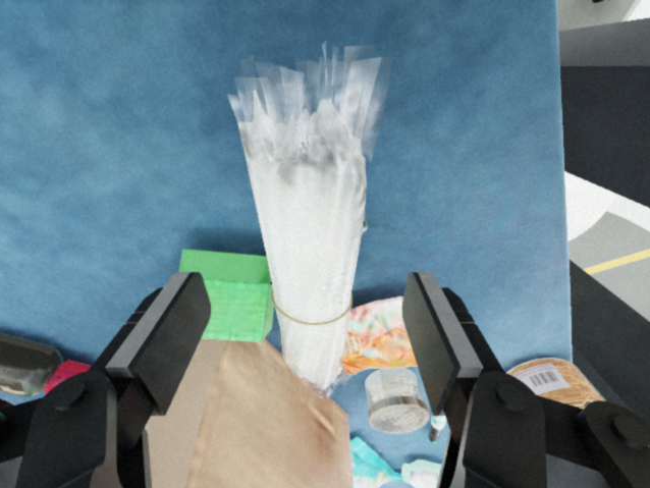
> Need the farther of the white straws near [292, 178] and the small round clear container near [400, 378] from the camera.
The small round clear container, it's more distant.
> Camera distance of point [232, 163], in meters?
0.171 m.
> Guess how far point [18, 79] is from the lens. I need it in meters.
Point [18, 79] sits about 0.146 m away.
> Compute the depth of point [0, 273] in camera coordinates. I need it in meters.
Estimated at 0.216 m.
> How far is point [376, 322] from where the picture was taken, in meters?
Depth: 0.216 m.
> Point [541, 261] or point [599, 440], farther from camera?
Point [541, 261].
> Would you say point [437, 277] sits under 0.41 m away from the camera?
Yes
